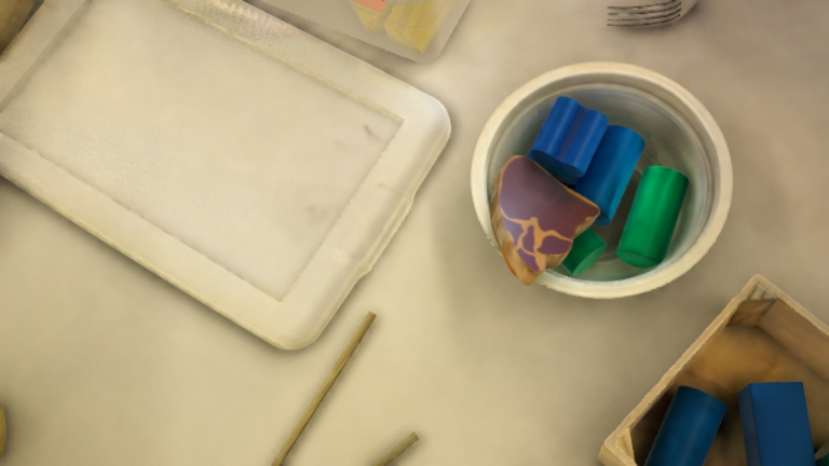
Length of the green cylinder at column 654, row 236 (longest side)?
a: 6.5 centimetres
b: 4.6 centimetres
a
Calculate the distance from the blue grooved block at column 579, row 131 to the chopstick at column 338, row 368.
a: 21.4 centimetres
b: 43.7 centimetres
a
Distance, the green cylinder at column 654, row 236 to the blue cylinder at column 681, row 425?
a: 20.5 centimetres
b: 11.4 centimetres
b
